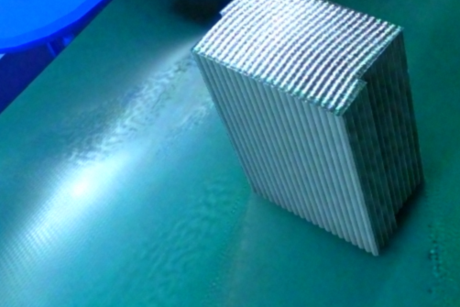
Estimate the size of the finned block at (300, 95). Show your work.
Real span ≈ 14.1 cm
Edges: (197, 41), (422, 159)
Apparent span = sqrt((422 - 197)^2 + (159 - 41)^2) = 254 px
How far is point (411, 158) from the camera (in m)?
0.427
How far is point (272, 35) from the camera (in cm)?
37.2
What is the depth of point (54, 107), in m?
0.537
